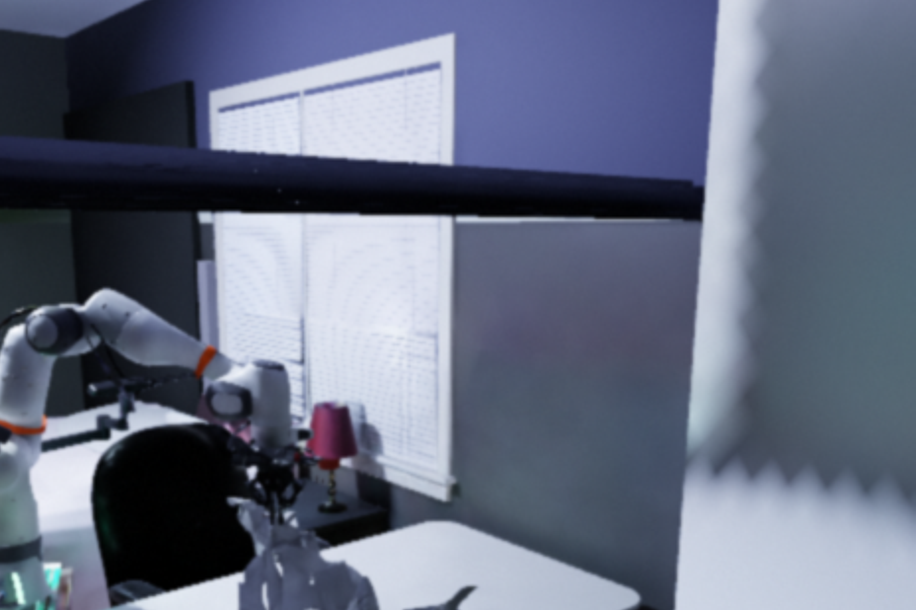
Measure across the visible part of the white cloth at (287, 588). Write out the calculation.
Real size ≈ 27.2 cm
Edge pixels: (239, 591), (370, 584)
Apparent size = √((370 - 239)² + (591 - 584)²) = 131 px
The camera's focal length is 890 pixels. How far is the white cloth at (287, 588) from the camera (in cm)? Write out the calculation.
Distance from the camera = focal length × real size / apparent size = 890 × 27.2 / 131 = 184.8 cm
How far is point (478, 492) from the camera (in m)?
2.740
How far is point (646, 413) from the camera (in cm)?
221.9
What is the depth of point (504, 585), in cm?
227.7
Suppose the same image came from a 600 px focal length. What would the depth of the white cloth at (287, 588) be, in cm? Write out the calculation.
Distance from the camera = focal length × real size / apparent size = 600 × 27.2 / 131 = 124.6 cm
